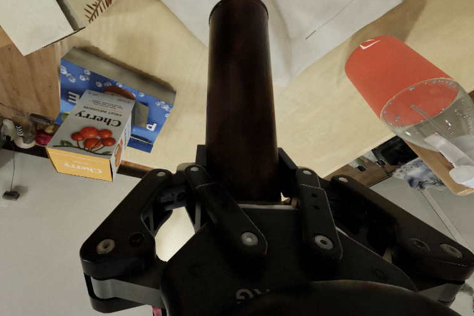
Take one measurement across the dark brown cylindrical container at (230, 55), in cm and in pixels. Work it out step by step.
Actual size: about 5.1 cm
Opposite edges: (206, 101), (273, 96)
Apparent size = sqrt((273 - 206)^2 + (101 - 96)^2) = 67 px
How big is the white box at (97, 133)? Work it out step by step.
Actual size: about 15.2 cm
Opposite edges: (72, 174), (121, 97)
Apparent size = sqrt((121 - 72)^2 + (174 - 97)^2) = 91 px
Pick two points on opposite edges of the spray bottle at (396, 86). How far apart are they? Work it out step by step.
Actual size: about 18.5 cm
Opposite edges: (351, 53), (463, 135)
Apparent size = sqrt((463 - 351)^2 + (135 - 53)^2) = 139 px
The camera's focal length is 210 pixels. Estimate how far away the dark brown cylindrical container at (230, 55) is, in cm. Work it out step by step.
Distance = focal length * actual size / apparent size = 210 * 5.1 / 67 = 16.0 cm
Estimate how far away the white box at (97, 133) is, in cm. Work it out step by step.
Distance = focal length * actual size / apparent size = 210 * 15.2 / 91 = 35.1 cm
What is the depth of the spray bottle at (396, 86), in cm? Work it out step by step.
Distance = focal length * actual size / apparent size = 210 * 18.5 / 139 = 27.9 cm
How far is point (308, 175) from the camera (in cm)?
12.1
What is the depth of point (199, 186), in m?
0.098
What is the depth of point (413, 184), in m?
1.376
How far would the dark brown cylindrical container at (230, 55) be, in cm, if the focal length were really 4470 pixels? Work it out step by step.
Distance = focal length * actual size / apparent size = 4470 * 5.1 / 67 = 340.3 cm
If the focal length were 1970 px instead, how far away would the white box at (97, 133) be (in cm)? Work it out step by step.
Distance = focal length * actual size / apparent size = 1970 * 15.2 / 91 = 329.1 cm
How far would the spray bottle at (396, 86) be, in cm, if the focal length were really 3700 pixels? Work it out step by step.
Distance = focal length * actual size / apparent size = 3700 * 18.5 / 139 = 492.4 cm
